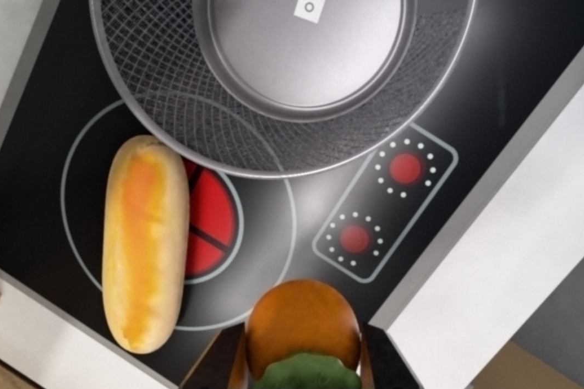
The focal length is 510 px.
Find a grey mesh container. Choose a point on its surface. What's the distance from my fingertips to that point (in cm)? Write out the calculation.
Where the fingertips would meet: pixel (303, 352), depth: about 17.7 cm
Grey mesh container: pixel (321, 70), depth: about 21.5 cm
Ahead = object depth - fingertip depth = 21.5 - 17.7 = 3.8 cm
Right of the fingertips: about 0.7 cm
Down from the fingertips: about -10.7 cm
Straight-line distance = sqrt(ahead^2 + right^2 + down^2) = sqrt(3.8^2 + 0.7^2 + (-10.7)^2) = 11.4 cm
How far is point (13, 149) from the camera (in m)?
0.252
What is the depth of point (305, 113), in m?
0.221
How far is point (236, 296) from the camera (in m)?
0.251
